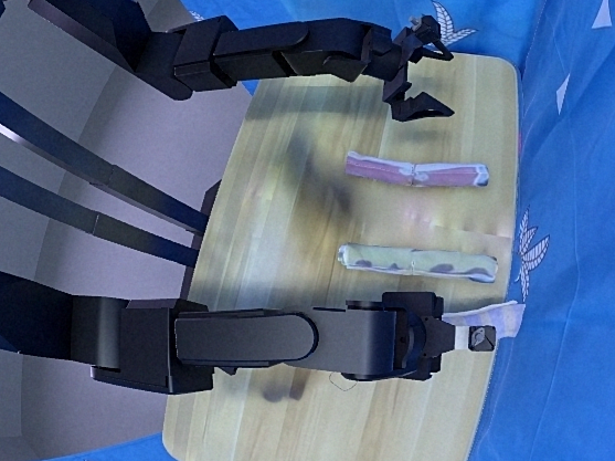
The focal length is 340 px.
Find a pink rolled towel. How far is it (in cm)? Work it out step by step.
Position in the image: (424, 178)
Edges: (345, 165), (488, 179)
Apparent span = √((488 − 345)² + (179 − 165)²) = 144 px
Physical span ≈ 25.4 cm
Distance = focal length × physical span ÷ apparent span = 340 × 25.4 ÷ 144 = 60.0 cm
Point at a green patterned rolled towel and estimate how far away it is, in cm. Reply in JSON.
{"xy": [466, 266], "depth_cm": 49.4}
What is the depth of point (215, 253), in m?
0.638
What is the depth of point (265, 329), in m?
0.273
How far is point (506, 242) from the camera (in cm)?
52.8
